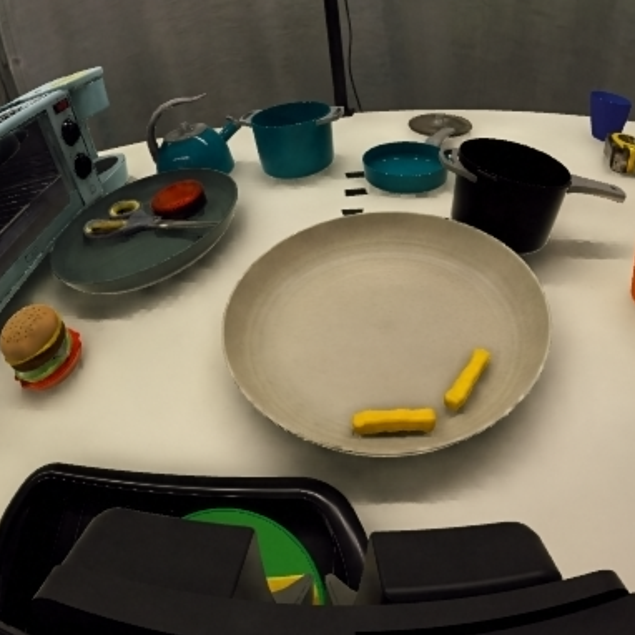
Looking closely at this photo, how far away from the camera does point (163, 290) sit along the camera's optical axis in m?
0.412

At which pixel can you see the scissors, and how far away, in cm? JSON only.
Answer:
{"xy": [117, 225], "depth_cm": 49.5}

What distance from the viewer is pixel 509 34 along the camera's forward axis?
2.591ft

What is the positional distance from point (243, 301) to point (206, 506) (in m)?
0.172

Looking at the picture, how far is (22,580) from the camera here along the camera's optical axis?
0.194 meters

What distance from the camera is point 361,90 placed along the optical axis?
37.47 inches

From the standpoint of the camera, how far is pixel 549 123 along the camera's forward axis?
2.060 feet

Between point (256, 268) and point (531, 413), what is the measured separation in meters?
0.251

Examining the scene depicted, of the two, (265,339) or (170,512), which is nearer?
(170,512)

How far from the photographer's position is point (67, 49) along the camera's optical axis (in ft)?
2.881

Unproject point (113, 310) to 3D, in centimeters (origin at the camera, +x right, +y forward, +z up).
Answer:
(-21.2, 40.1, 0.6)

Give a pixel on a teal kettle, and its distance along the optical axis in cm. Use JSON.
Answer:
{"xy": [211, 143], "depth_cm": 55.5}

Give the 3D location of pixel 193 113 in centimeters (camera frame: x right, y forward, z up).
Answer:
(-34.6, 102.3, 55.6)

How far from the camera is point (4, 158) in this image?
33.1 cm

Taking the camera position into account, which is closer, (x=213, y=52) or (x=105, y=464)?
(x=105, y=464)

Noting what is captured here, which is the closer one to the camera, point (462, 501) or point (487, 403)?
point (462, 501)

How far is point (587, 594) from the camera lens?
0.090ft

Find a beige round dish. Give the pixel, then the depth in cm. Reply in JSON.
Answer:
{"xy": [326, 354], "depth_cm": 31.8}

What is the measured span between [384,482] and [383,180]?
1.181 feet

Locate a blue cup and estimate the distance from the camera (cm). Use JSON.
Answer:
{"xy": [614, 117], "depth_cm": 51.3}

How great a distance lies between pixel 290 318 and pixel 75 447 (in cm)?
21.1
